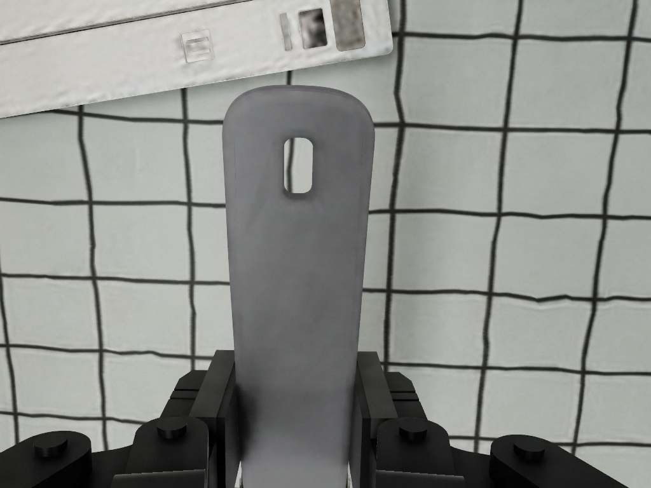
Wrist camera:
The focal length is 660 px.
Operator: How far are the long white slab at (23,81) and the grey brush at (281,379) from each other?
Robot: Between the long white slab at (23,81) and the grey brush at (281,379), the distance is 20.6cm.
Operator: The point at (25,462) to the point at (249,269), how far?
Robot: The distance of the point at (25,462) from the point at (249,269) is about 4.6cm.
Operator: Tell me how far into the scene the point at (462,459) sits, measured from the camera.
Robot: Looking through the camera, the point at (462,459) is about 11.4cm away.
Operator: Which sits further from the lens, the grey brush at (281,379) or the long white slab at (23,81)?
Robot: Between the long white slab at (23,81) and the grey brush at (281,379), the more distant from the lens is the long white slab.
